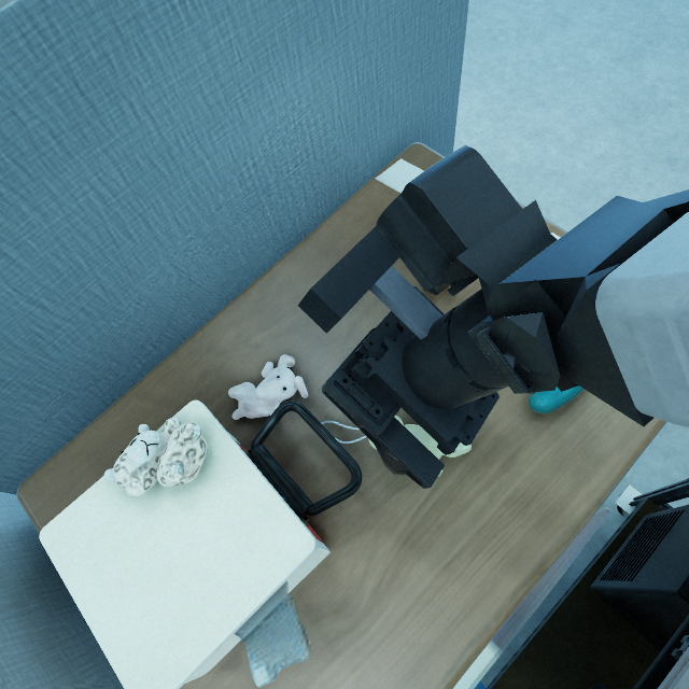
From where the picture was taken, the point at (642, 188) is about 133.3 cm away.
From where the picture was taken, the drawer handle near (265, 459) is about 41.5 cm away.
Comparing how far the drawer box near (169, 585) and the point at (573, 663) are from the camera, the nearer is the drawer box near (169, 585).
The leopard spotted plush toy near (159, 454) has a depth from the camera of 36.0 cm.
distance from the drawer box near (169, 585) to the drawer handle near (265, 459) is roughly 11.5 cm
